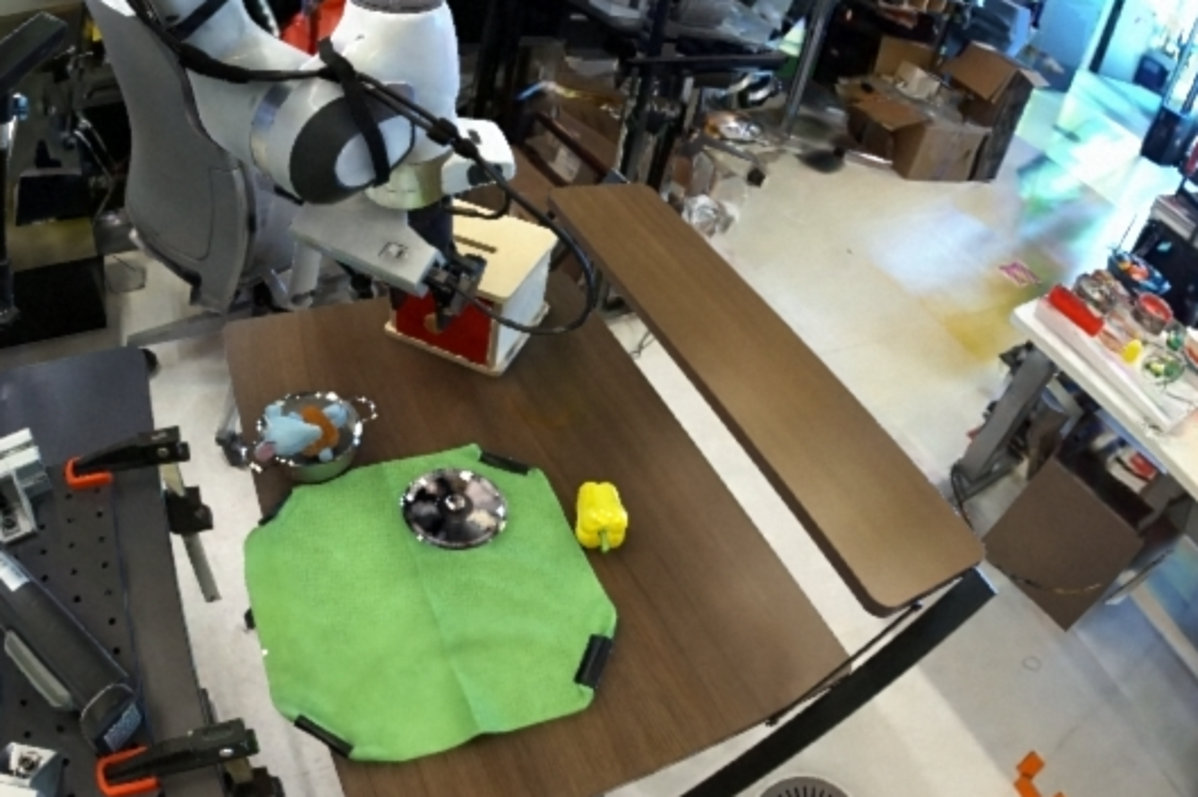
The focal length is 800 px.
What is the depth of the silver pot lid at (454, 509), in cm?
73.9
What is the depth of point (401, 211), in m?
0.643
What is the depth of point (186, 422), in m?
1.666
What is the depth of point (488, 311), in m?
0.610
